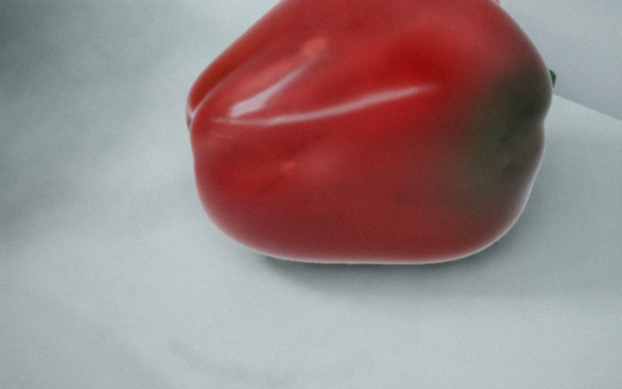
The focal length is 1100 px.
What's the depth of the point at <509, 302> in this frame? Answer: 29.0 centimeters
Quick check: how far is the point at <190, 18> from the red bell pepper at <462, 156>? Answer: 15.9 centimeters
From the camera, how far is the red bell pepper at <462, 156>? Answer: 25.7 centimeters
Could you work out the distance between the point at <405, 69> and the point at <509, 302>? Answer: 7.5 centimeters
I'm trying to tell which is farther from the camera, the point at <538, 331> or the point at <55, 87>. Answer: The point at <55, 87>
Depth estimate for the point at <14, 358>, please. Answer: 27.8 centimeters
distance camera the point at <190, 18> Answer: 38.6 centimeters
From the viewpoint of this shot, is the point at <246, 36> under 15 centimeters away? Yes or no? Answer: No
